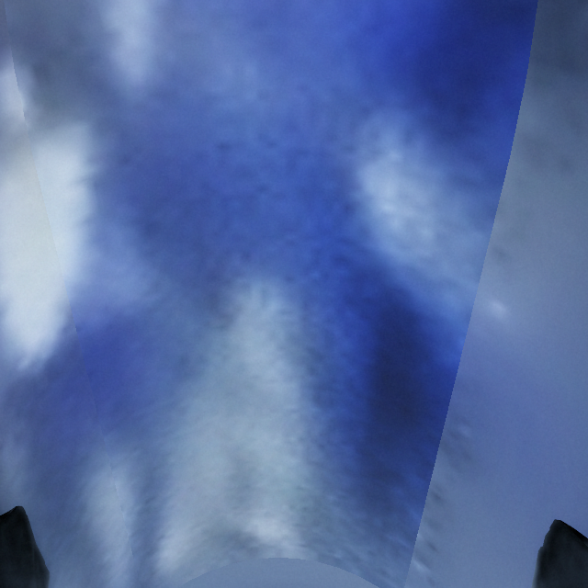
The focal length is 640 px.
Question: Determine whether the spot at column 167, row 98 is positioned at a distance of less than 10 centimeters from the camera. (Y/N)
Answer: Y

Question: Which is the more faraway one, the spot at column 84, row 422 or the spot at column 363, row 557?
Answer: the spot at column 363, row 557

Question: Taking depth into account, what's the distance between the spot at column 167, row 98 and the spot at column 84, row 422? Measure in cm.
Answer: approx. 4.3 centimeters

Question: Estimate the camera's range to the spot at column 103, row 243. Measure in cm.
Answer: approx. 7.2 centimeters

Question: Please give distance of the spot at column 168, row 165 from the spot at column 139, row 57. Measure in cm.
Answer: approx. 1.2 centimeters

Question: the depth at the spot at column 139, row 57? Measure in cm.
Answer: approx. 6.2 centimeters

